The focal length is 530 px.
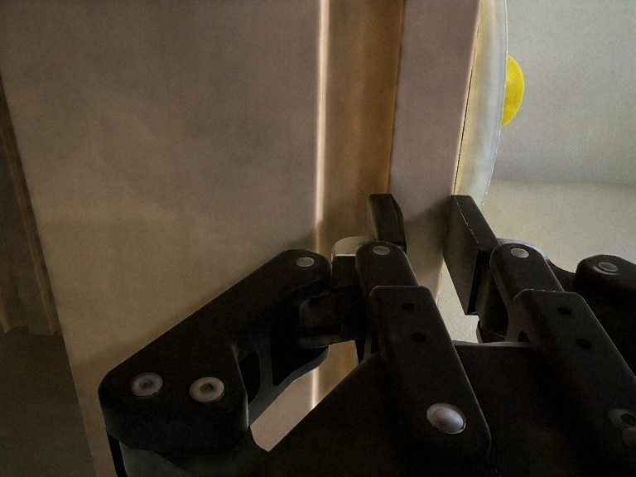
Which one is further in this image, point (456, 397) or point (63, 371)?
point (63, 371)

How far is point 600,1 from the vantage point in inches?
39.97

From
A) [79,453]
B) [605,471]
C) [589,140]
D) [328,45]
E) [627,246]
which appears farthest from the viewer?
[589,140]

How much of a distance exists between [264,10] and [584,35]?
1106mm

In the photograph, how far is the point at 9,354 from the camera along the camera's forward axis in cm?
59.6

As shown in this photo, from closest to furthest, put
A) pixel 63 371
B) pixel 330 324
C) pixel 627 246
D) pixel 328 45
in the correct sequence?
1. pixel 330 324
2. pixel 328 45
3. pixel 63 371
4. pixel 627 246

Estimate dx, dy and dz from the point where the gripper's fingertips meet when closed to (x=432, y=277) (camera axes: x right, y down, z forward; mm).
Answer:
(7, 19, 8)

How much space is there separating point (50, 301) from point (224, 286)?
0.338m

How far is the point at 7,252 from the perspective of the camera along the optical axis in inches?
17.08

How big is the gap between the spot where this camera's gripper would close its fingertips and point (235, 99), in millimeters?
68

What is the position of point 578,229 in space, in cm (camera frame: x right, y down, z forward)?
(47.0, -1.6, 94.8)

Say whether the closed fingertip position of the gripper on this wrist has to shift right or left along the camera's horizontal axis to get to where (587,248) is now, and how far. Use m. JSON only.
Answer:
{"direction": "right", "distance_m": 0.421}

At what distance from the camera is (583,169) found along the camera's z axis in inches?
45.93

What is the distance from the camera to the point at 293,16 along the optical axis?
14.3 centimetres

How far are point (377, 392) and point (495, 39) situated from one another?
1.137 ft

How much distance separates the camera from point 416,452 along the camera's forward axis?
0.230ft

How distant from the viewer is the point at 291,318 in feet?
0.400

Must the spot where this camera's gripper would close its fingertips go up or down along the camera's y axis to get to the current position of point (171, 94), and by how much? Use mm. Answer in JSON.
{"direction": "up", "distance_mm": 36}

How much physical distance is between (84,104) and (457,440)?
14.0 centimetres

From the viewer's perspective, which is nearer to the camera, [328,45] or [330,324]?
[330,324]

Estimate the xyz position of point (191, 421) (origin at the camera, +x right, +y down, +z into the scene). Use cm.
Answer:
(-1.9, 2.7, 7.9)

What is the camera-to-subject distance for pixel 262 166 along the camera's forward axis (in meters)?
0.163

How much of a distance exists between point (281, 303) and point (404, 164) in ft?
0.239

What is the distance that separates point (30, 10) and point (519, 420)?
15.7 cm

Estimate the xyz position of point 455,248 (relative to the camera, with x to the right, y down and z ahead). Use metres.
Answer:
(0.041, 0.003, 0.155)

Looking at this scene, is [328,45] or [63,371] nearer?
[328,45]

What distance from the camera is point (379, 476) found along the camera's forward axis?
0.071m
